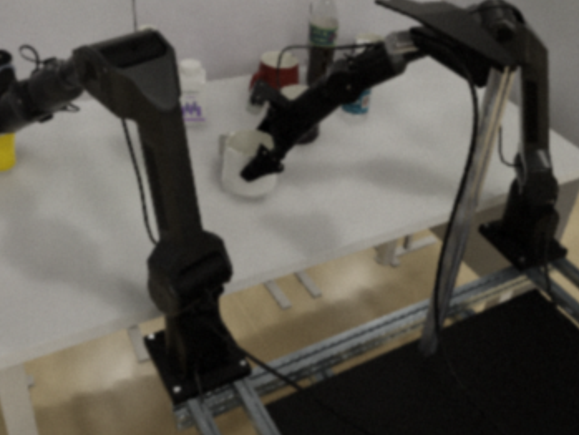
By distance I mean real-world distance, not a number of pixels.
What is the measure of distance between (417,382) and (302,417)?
0.570 feet

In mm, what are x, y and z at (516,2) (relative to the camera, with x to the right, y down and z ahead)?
(523, -494, 1497)

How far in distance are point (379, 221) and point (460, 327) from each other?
0.737ft

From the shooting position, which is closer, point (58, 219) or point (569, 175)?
point (58, 219)

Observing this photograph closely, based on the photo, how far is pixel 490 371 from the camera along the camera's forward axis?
1005mm

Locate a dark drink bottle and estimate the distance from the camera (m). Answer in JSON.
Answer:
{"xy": [329, 12], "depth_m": 1.388}

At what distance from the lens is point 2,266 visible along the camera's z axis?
1032 mm

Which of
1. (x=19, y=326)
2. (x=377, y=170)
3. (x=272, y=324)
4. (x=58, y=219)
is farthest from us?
(x=272, y=324)

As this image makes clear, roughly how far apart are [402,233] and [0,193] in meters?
0.664

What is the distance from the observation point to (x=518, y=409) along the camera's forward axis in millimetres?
956

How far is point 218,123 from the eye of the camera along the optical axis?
137.7 cm

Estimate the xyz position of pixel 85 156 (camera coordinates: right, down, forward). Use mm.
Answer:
(-361, -110, 1256)

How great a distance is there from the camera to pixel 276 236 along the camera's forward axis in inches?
44.13

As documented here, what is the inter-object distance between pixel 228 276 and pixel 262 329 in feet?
3.342

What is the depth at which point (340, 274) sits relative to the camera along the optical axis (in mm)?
2111

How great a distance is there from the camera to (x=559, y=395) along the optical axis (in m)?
0.977

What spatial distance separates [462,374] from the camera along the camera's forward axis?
3.274 ft

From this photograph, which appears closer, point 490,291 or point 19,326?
point 19,326
